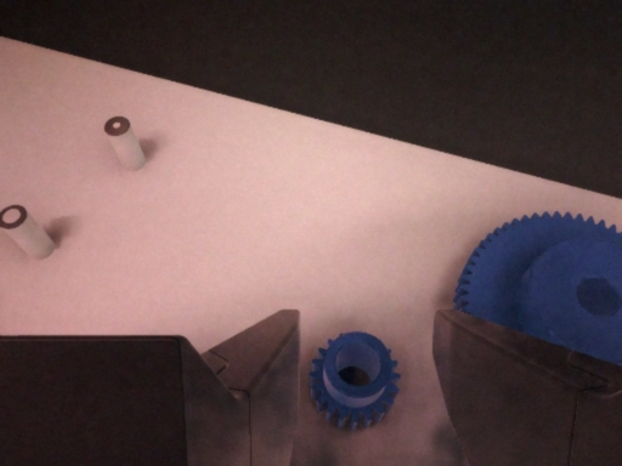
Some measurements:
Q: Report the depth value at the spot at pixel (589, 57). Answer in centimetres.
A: 21.0
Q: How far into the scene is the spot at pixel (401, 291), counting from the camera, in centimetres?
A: 15.5
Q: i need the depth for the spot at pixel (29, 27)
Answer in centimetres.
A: 21.8
